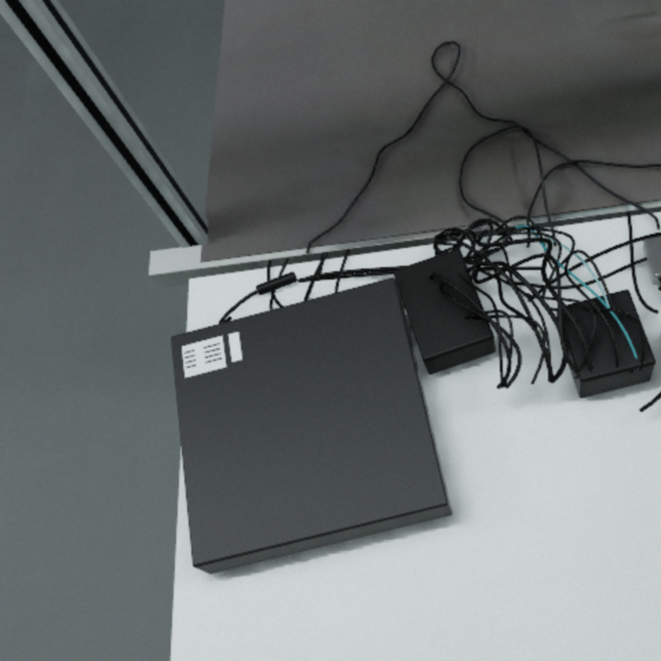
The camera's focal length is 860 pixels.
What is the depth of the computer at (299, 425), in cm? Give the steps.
Real span ≈ 30.3 cm
Edge pixels: (181, 455), (425, 395)
Span in the image = √((425 − 181)² + (455 − 395)²) = 251 px
Depth = focal length × real span ÷ span in the image = 860 × 30.3 ÷ 251 = 103.8 cm
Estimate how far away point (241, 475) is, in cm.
101.0
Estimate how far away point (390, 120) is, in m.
1.25
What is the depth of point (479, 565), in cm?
97.3
